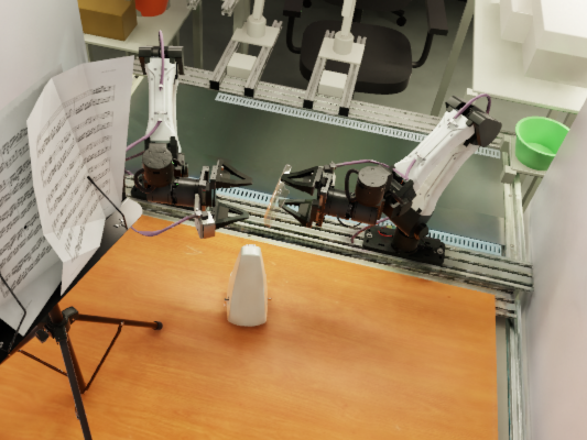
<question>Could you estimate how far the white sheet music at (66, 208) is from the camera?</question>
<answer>approximately 0.82 m</answer>
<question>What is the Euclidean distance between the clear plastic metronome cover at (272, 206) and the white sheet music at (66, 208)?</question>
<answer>approximately 0.48 m</answer>
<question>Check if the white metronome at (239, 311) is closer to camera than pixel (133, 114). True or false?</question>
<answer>true</answer>
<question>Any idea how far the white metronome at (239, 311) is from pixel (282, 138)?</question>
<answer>approximately 0.65 m</answer>
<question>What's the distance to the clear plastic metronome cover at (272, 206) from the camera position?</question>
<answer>approximately 1.22 m</answer>
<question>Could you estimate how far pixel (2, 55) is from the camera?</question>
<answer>approximately 1.27 m</answer>
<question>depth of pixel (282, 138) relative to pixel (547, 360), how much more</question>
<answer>approximately 0.49 m</answer>
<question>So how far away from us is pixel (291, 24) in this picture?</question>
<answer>approximately 2.61 m</answer>
